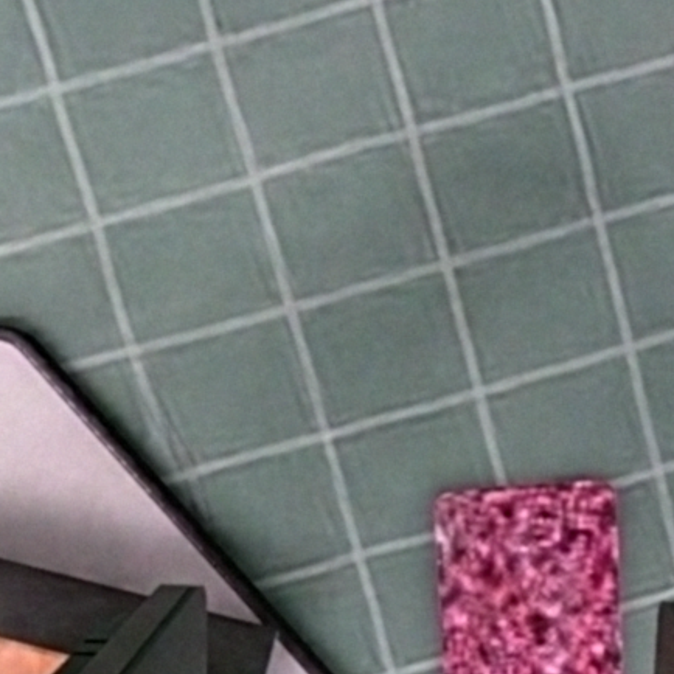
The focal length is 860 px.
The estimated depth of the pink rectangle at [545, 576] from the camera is ten inches.
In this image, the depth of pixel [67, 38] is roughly ten inches.
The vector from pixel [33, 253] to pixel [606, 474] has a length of seven inches.
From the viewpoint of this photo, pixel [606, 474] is ten inches away.
